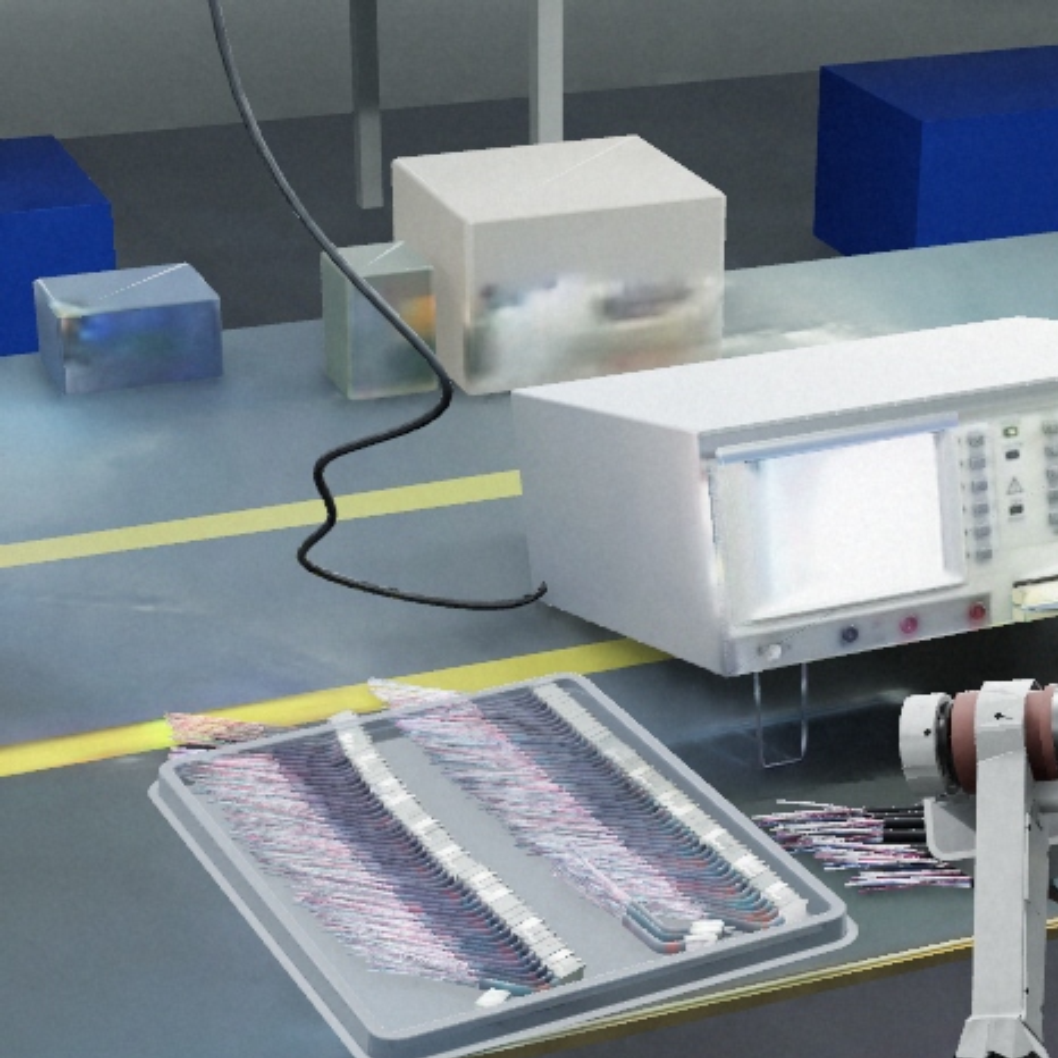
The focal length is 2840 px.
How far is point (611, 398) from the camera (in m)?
1.926
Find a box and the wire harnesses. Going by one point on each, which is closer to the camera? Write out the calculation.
Box: at (141, 332), depth: about 241.4 cm
Wire harnesses: at (593, 807), depth: about 177.3 cm
Compare the depths: 177.3 < 241.4
Closer to the camera: wire harnesses
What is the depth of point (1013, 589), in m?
1.821
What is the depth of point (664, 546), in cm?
180.7
